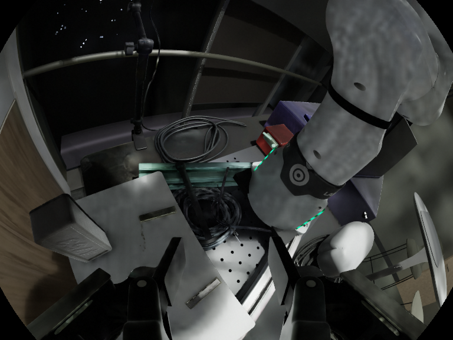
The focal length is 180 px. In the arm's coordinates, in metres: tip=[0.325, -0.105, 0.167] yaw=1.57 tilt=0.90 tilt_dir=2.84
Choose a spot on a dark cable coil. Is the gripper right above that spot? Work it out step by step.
Dark cable coil: pixel (305, 255)
Going straight down, the gripper lands at: (188, 268)
Offset right in the picture: about 0.273 m
Offset up in the picture: about 0.033 m
Picture right, in the arm's axes = (cos(yaw), sin(yaw)) = (cos(1.57), sin(1.57)) = (0.001, 1.000)
Picture up, in the arm's axes = (-sin(yaw), cos(yaw)) = (-1.000, 0.001)
Move = offset right * picture right + offset up * picture up = 0.273 * (0.001, 1.000) + 0.033 * (-1.000, 0.001) = (-0.033, 0.273) m
New position = tip + move = (0.325, -0.105) + (-0.033, 0.273) = (0.292, 0.168) m
Distance to move = sqrt((-0.033)^2 + 0.273^2) = 0.275 m
Lined up (within 0.02 m)? 0.275 >= 0.02, so no
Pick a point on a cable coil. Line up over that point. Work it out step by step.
Cable coil: pixel (160, 151)
Going straight down, the gripper lands at: (188, 268)
Offset right in the picture: about -0.085 m
Offset up in the picture: about 0.241 m
Picture right, in the arm's axes = (cos(yaw), sin(yaw)) = (cos(1.57), sin(1.57)) = (0.001, 1.000)
Picture up, in the arm's axes = (-sin(yaw), cos(yaw)) = (-1.000, 0.001)
Move = offset right * picture right + offset up * picture up = -0.085 * (0.001, 1.000) + 0.241 * (-1.000, 0.001) = (-0.241, -0.085) m
New position = tip + move = (0.325, -0.105) + (-0.241, -0.085) = (0.084, -0.190) m
Distance to move = sqrt((-0.241)^2 + (-0.085)^2) = 0.256 m
Lined up before moving (within 0.02 m)? 0.256 >= 0.02, so no
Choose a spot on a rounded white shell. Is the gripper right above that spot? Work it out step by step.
Rounded white shell: pixel (347, 240)
Going straight down, the gripper lands at: (188, 268)
Offset right in the picture: about 0.330 m
Offset up in the picture: about 0.038 m
Picture right, in the arm's axes = (cos(yaw), sin(yaw)) = (cos(1.57), sin(1.57)) = (0.001, 1.000)
Picture up, in the arm's axes = (-sin(yaw), cos(yaw)) = (-1.000, 0.001)
Move = offset right * picture right + offset up * picture up = 0.330 * (0.001, 1.000) + 0.038 * (-1.000, 0.001) = (-0.038, 0.330) m
New position = tip + move = (0.325, -0.105) + (-0.038, 0.330) = (0.287, 0.225) m
Distance to move = sqrt((-0.038)^2 + 0.330^2) = 0.332 m
Lined up (within 0.02 m)? 0.332 >= 0.02, so no
